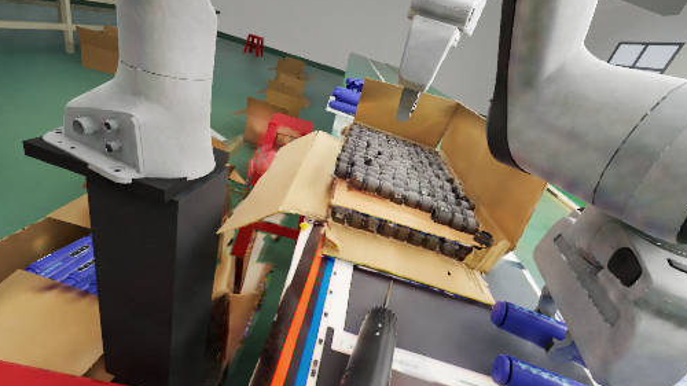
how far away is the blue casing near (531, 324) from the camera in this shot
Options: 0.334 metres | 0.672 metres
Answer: 0.334 metres
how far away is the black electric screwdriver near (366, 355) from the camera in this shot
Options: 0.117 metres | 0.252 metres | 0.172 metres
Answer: 0.252 metres
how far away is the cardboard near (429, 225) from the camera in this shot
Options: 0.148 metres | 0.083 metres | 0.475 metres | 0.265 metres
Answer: 0.475 metres
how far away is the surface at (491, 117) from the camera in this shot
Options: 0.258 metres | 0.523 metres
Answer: 0.258 metres
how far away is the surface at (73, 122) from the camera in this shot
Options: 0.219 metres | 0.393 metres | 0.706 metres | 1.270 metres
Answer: 0.393 metres
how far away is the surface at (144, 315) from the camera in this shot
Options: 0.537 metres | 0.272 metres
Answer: 0.537 metres
